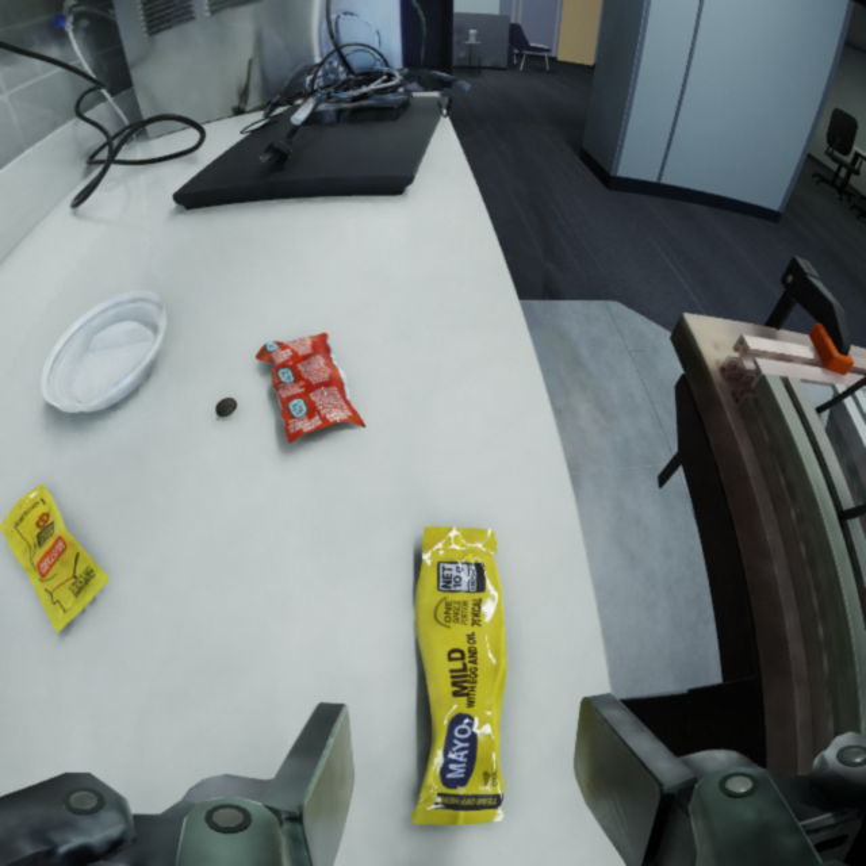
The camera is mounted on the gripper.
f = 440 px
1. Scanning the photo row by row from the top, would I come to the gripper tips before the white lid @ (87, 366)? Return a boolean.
False
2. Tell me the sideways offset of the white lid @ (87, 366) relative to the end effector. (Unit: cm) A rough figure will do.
left: 22
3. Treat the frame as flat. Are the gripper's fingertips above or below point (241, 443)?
Below
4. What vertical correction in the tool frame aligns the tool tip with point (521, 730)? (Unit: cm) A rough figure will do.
down: 3
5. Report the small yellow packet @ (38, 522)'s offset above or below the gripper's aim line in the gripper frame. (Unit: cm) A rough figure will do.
up: 3
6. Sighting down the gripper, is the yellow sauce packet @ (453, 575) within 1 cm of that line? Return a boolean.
False
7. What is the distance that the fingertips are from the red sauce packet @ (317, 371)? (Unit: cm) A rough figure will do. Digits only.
16
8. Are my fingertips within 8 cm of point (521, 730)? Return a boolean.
True
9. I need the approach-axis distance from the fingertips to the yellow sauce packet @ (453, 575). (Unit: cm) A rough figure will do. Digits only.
7
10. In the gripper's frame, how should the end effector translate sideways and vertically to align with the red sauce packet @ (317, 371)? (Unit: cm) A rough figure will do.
left: 6, up: 11
